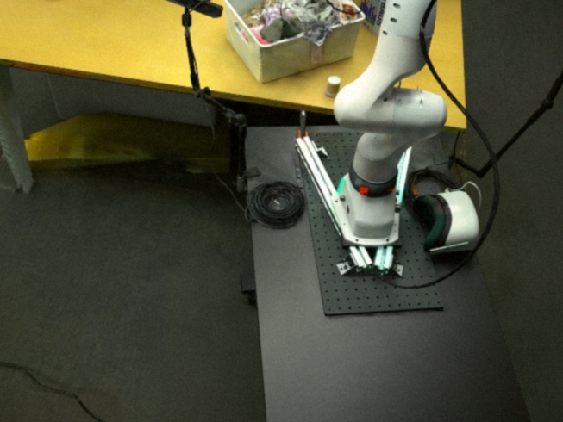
Please compute the straight-line distance between the white headset at [448, 231] and the spot at [114, 403]. Measure in m. Round it.
1.3 m.
What's the straight distance from the spot at [412, 121] over to the spot at [403, 307]? Measure in m. Round it.
0.5 m.
What distance is the white headset at [448, 231] from the camera at? Measure in m. Round it.
1.6 m.
Compute the depth of the grey white cloth at [301, 10] in camera coordinates. Measure in m. Round it.
1.9 m.
Guess how far the white plastic bin at [272, 64] is from the lens. Measure in m. Round it.
2.0 m.
Is the spot at [114, 403] further back in the scene than the spot at [412, 121]? Return a boolean.
True
Depth reading at the spot at [306, 363]? Measure in m. Round it.
1.5 m.
